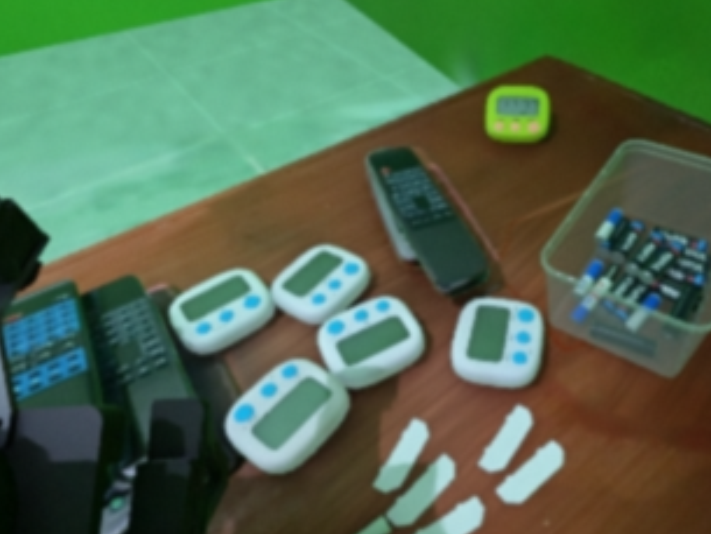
Operator: The clear plastic box seen at (663,194) is how far from the camera? Give it in inches.
Robot: About 17.9 in
Operator: Of the surface at (47,469) and the surface at (171,392), which sits deeper in the scene?
Robot: The surface at (171,392)
Operator: Which of the surface at (220,488) and the black remote seen at (430,215) is the camera farther from?
Robot: The black remote seen at (430,215)
Operator: Roughly how far is the black remote seen at (430,215) from the clear plastic box seen at (663,194) in the actual scene? Give it in inches.
Robot: About 8.7 in
Operator: Where along the depth axis is the surface at (50,467), counting from the camera? Give it in inches.
Robot: About 7.8 in
